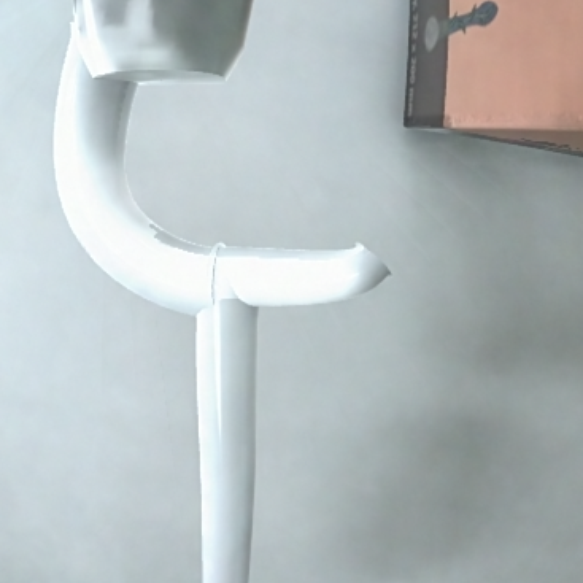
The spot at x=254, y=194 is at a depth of 19.7 centimeters.
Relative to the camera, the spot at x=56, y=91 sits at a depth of 17.2 centimeters.
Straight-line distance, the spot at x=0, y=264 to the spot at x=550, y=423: 26.7 centimeters.
